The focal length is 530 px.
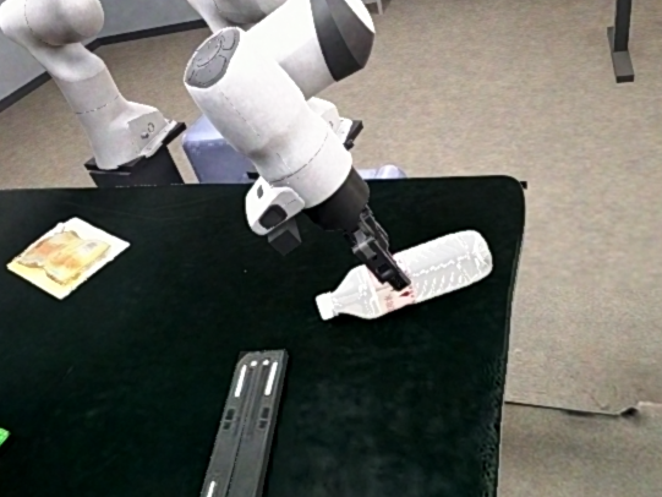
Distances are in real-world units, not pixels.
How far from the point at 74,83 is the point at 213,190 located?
398 mm

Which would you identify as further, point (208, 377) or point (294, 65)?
point (208, 377)

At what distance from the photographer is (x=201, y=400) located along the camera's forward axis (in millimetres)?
672

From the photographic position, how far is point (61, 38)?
1058mm

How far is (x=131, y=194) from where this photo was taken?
3.772ft

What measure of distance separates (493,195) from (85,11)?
0.848m

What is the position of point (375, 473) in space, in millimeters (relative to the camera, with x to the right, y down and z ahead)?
(44, 226, 547)

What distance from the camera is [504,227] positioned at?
0.777m

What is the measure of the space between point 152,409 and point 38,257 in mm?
477

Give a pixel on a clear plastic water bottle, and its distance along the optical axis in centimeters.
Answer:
(360,287), 67.2 centimeters

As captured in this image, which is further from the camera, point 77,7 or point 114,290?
point 77,7

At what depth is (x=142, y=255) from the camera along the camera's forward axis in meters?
0.956

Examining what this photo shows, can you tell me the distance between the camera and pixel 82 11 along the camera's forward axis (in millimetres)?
1023

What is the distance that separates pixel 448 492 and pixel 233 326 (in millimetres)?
370

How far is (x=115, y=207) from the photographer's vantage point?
112.0cm

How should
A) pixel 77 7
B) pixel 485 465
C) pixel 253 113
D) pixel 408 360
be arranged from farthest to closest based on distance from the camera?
pixel 77 7
pixel 408 360
pixel 485 465
pixel 253 113

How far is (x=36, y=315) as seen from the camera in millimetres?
897

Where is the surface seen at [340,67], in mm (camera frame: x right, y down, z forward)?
(10, -186, 545)
